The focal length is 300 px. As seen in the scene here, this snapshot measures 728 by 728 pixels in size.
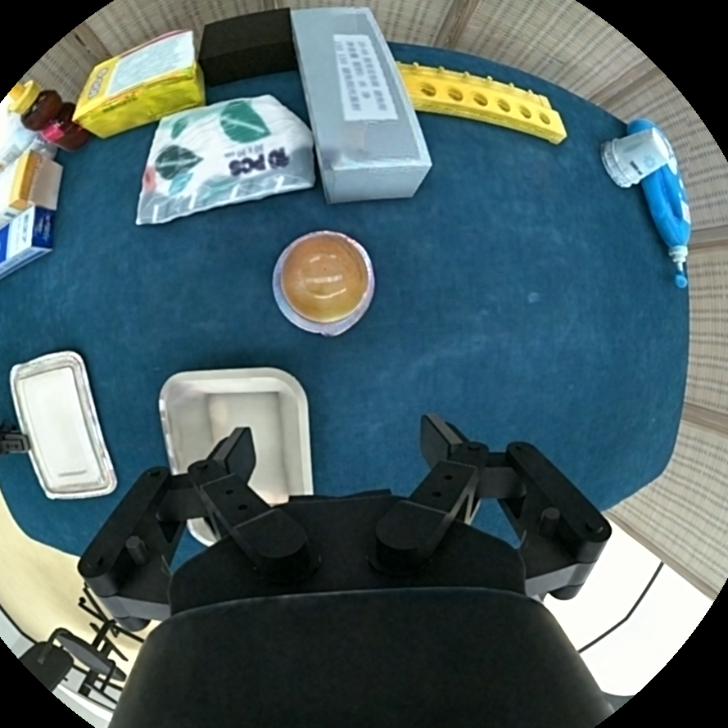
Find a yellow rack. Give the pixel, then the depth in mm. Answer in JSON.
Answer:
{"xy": [495, 97], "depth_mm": 225}

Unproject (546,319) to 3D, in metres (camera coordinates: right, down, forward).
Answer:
(0.204, -0.050, 0.291)

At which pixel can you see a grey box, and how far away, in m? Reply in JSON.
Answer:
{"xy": [350, 137], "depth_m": 0.183}

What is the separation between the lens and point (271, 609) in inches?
0.86

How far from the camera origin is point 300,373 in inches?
10.45

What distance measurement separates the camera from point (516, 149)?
0.26 metres

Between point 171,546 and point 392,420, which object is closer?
point 171,546

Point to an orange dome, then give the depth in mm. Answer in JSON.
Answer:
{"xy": [341, 280], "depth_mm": 203}

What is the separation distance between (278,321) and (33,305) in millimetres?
346

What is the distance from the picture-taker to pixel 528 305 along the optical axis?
0.936 ft

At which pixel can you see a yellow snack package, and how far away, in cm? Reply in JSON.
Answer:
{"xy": [162, 83], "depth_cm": 14.6}

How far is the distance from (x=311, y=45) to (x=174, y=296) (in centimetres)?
27.9

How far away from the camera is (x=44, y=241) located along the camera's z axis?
0.19 m

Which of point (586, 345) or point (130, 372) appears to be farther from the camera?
point (586, 345)

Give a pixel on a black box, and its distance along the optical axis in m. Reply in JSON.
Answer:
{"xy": [226, 54], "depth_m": 0.162}

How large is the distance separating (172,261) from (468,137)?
1.097 feet

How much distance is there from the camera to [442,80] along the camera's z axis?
217 mm

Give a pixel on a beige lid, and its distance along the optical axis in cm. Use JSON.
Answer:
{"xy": [80, 471], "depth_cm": 22.4}

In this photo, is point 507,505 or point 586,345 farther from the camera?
point 586,345

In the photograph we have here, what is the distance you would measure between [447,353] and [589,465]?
0.975ft

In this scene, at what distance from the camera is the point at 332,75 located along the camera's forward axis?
171mm

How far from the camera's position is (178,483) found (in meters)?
0.09

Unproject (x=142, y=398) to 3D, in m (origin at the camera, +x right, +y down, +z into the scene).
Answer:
(-0.225, 0.034, 0.247)
